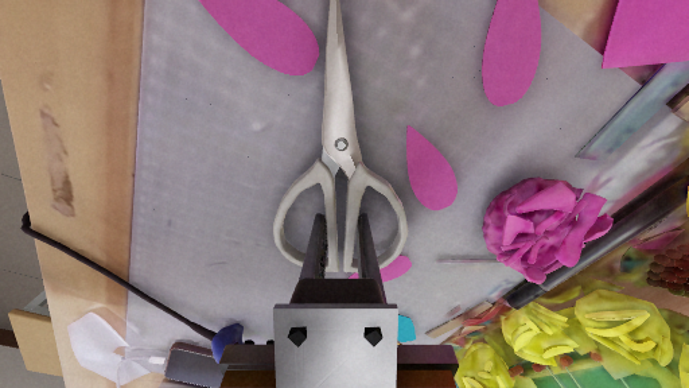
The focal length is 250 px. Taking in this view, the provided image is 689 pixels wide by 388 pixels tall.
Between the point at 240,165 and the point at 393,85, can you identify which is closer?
the point at 393,85

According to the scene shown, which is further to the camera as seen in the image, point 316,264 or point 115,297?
point 115,297

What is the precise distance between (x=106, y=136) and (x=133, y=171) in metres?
0.02

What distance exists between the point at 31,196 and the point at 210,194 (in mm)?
122

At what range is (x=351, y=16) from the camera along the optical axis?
0.379 feet

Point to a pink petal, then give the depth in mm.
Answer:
[267,45], 119 mm

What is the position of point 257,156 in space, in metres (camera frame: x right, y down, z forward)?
(-0.053, -0.022, 0.153)

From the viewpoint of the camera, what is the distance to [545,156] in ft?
0.50

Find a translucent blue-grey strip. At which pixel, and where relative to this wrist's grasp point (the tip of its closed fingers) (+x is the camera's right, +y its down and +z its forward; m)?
(623, 119), offset (0.155, -0.064, -0.032)

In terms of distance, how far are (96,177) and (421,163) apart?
0.21 meters

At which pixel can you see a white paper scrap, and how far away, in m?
(86,336), 0.249 m

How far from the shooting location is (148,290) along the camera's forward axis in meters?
0.22

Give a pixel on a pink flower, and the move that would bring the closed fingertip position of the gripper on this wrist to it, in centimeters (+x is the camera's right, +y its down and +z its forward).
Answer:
[517, 222], offset (10.1, -0.7, -2.5)

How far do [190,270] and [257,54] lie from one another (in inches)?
6.91

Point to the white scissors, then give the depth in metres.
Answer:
[345,138], 0.134 metres

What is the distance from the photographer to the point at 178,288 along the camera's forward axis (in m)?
0.22

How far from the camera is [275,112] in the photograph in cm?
13.9

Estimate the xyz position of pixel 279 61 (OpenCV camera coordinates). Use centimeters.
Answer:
(-3.2, -6.4, 12.2)

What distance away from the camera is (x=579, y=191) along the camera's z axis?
147mm

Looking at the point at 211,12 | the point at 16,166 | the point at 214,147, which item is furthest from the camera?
the point at 16,166

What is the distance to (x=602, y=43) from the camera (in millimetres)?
122

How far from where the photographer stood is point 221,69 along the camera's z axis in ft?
0.42
